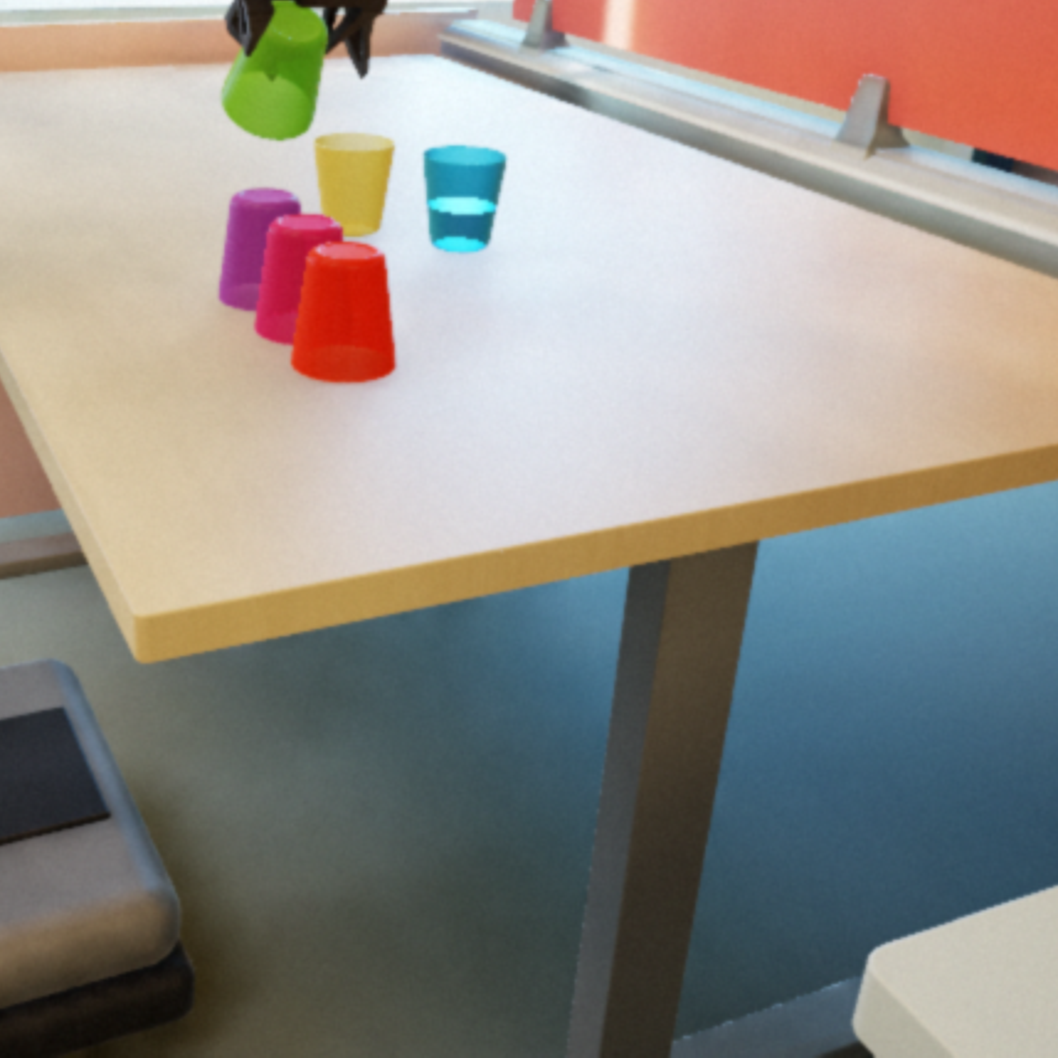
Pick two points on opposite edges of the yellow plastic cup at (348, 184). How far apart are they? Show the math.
Actual size: about 6.4 cm
Edge pixels: (318, 184), (387, 184)
Apparent size = 387 - 318 = 69 px
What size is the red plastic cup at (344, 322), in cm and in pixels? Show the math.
Actual size: about 10.0 cm
Edge pixels: (344, 242), (344, 381)
Apparent size = 381 - 242 = 139 px
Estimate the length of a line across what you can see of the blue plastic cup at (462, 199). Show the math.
Actual size: about 6.4 cm
Edge pixels: (427, 199), (497, 199)
Apparent size = 497 - 427 = 70 px
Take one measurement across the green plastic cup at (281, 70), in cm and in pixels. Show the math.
Actual size: about 6.7 cm
Edge pixels: (236, 55), (320, 83)
Apparent size = sqrt((320 - 236)^2 + (83 - 55)^2) = 89 px
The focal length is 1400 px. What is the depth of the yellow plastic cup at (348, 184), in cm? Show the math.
Depth = focal length * actual size / apparent size = 1400 * 6.4 / 69 = 129.9 cm
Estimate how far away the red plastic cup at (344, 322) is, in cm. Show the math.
Depth = focal length * actual size / apparent size = 1400 * 10.0 / 139 = 100.7 cm
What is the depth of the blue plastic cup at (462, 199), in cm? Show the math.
Depth = focal length * actual size / apparent size = 1400 * 6.4 / 70 = 128.0 cm
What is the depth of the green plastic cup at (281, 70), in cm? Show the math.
Depth = focal length * actual size / apparent size = 1400 * 6.7 / 89 = 105.4 cm
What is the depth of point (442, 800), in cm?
173.1
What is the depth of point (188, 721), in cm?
186.6
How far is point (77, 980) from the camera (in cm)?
127.8
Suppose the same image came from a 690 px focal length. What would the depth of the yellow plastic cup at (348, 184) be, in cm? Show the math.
Depth = focal length * actual size / apparent size = 690 * 6.4 / 69 = 64.0 cm
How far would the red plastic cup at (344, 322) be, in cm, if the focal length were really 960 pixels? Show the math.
Depth = focal length * actual size / apparent size = 960 * 10.0 / 139 = 69.1 cm
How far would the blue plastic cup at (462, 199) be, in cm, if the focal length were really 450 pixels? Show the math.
Depth = focal length * actual size / apparent size = 450 * 6.4 / 70 = 41.1 cm
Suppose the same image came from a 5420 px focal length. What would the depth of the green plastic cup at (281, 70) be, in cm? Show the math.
Depth = focal length * actual size / apparent size = 5420 * 6.7 / 89 = 408.0 cm
